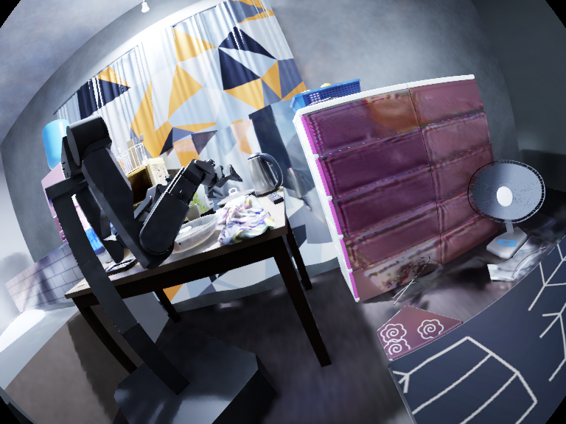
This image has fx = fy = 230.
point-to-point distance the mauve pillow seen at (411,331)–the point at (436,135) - 1.00 meters.
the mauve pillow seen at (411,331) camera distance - 0.84 meters.
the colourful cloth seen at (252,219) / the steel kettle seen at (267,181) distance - 0.53 meters.
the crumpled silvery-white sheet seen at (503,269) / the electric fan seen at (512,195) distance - 0.42 meters.
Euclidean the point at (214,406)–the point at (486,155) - 1.90 meters.
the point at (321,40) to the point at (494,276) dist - 1.82 meters.
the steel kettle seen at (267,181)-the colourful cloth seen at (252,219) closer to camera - The colourful cloth.
